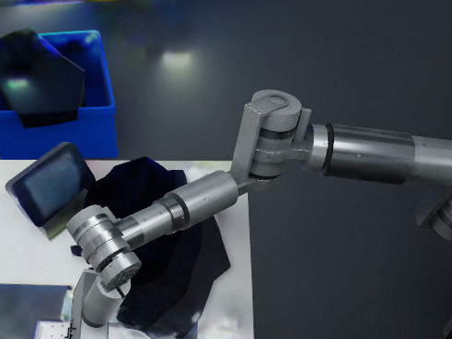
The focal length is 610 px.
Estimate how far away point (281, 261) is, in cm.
264.0
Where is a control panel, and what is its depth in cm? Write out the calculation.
Pixel: (44, 191)
Edge pixels: (24, 215), (89, 168)
Apparent size = √((89 − 24)² + (215 − 168)²) = 80 px
True size ≈ 21.7 cm
Depth = focal length × true size / apparent size = 610 × 21.7 / 80 = 165.5 cm
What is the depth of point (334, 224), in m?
2.73
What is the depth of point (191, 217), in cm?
87.7
